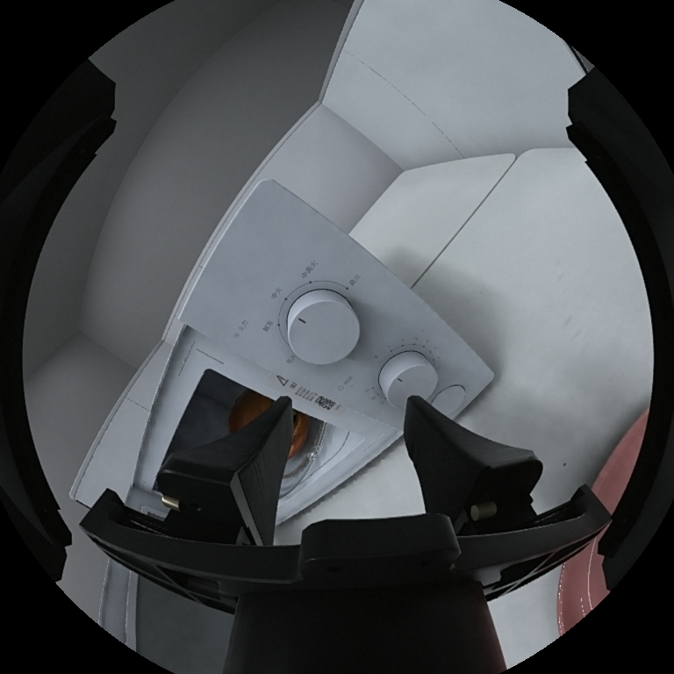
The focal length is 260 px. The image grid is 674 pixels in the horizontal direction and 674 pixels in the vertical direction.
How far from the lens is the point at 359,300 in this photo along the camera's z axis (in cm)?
14.4

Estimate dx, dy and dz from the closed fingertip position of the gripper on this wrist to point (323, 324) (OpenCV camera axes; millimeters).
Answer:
(-13, -44, 7)

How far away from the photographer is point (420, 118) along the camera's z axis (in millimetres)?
479

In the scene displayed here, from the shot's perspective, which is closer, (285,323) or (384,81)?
(285,323)

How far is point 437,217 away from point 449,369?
0.41 meters

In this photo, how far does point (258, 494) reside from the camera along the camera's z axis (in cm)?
6.3

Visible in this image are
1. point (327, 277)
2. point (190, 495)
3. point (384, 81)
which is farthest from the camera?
point (384, 81)

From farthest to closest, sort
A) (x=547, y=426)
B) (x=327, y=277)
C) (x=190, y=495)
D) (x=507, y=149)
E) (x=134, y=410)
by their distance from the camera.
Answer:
(x=134, y=410)
(x=507, y=149)
(x=547, y=426)
(x=327, y=277)
(x=190, y=495)

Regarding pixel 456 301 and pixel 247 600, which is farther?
pixel 456 301

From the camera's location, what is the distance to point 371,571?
0.02 metres

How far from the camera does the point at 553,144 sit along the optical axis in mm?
248

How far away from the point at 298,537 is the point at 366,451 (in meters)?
0.20

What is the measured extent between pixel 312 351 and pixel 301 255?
50mm

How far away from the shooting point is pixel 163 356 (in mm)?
963

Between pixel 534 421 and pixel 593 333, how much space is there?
0.317ft

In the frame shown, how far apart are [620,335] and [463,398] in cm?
16.3

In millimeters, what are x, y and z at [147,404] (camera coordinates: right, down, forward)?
(-685, 243, 737)

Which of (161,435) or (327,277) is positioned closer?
(327,277)

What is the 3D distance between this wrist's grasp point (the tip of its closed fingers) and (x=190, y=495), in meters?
0.09

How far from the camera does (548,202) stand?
0.782 feet

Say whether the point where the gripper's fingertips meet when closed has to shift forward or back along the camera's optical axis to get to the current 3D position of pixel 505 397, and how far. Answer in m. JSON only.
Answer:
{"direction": "forward", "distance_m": 0.080}

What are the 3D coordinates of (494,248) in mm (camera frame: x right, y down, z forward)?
(220, -123, 299)

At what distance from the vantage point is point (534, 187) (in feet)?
0.88

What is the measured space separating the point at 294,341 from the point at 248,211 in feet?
0.23

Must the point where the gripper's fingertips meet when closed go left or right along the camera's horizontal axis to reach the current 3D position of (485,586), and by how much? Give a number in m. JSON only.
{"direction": "right", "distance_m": 0.028}

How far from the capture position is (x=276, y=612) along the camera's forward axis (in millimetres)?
23

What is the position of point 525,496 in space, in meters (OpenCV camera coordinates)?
(0.058, 0.049, 0.053)
